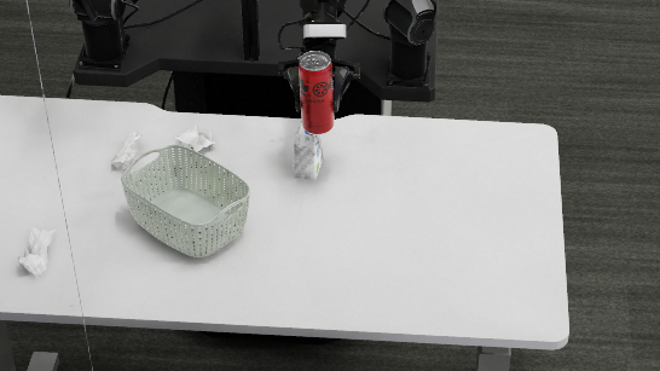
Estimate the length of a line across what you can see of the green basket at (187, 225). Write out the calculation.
Real size: about 17.3 cm
Opposite edges: (159, 240), (208, 158)
Size in pixels = sqrt((208 - 159)^2 + (240 - 158)^2) = 96 px
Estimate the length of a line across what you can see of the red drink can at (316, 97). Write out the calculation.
Real size: about 15.1 cm
Opposite edges: (314, 50), (318, 135)
Size in pixels = sqrt((318 - 314)^2 + (135 - 50)^2) = 85 px
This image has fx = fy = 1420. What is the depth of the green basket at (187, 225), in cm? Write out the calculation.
Depth = focal length * real size / size in pixels = 1420 * 17.3 / 96 = 255.9 cm
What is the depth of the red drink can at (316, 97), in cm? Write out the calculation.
Depth = focal length * real size / size in pixels = 1420 * 15.1 / 85 = 252.3 cm
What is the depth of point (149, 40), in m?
2.902
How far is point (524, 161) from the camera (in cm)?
267.3
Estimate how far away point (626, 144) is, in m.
3.967
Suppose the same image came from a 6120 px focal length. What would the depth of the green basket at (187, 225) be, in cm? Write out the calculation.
Depth = focal length * real size / size in pixels = 6120 * 17.3 / 96 = 1102.9 cm
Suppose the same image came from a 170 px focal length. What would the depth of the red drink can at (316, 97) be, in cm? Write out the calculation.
Depth = focal length * real size / size in pixels = 170 * 15.1 / 85 = 30.2 cm
